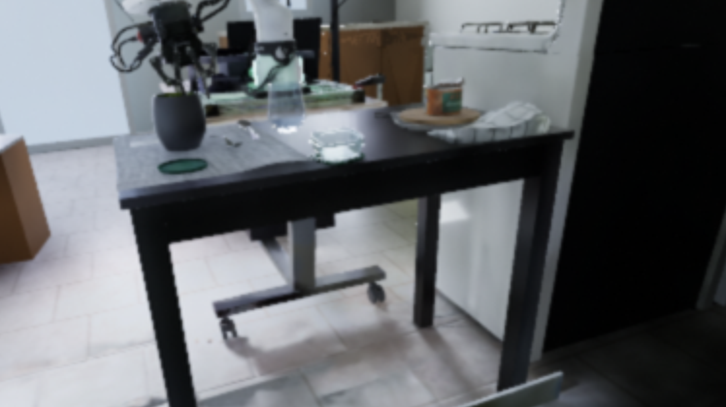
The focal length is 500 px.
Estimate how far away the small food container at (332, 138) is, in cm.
90.2
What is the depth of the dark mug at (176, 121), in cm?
95.2
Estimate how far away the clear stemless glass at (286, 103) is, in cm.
107.0
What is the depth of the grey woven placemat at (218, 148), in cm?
100.6
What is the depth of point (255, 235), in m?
2.149
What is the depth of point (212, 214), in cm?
83.7
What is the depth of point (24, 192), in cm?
234.6
